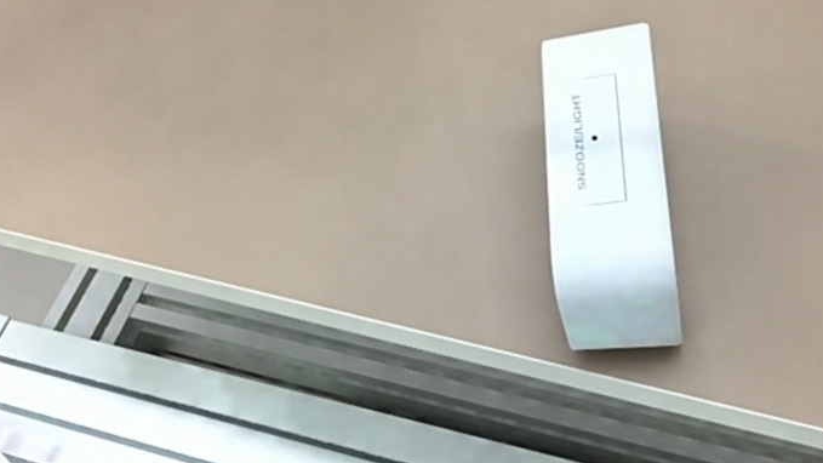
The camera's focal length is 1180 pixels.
The white block at (640, 290) length?
Options: 138 mm | 74 mm
-> 138 mm
Tell me how wide the white block at (640, 290) is.
Options: 46 mm | 69 mm
-> 46 mm
Find the distance between the white block at (640, 290) and the camera.
Options: 459 mm | 295 mm
-> 459 mm
